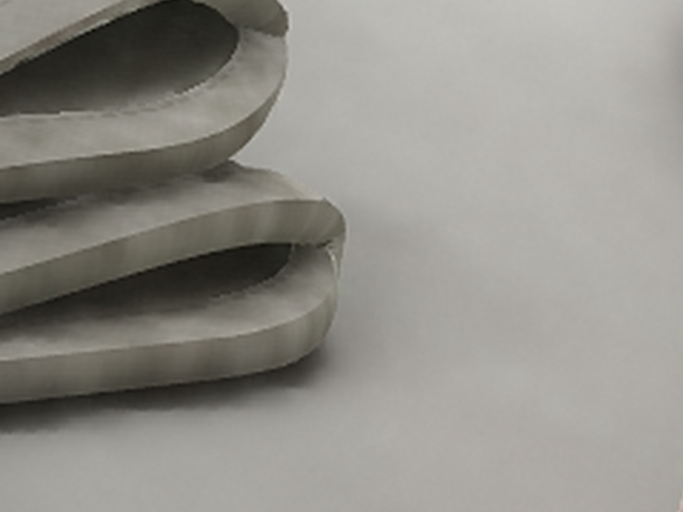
the spot at pixel <501, 316> depth value: 44 cm
the spot at pixel <430, 447> → the spot at pixel <501, 316> length: 4 cm
real distance the spot at pixel <1, 301> to the spot at pixel <384, 456>: 4 cm
distance from camera to the spot at pixel <447, 250>: 45 cm
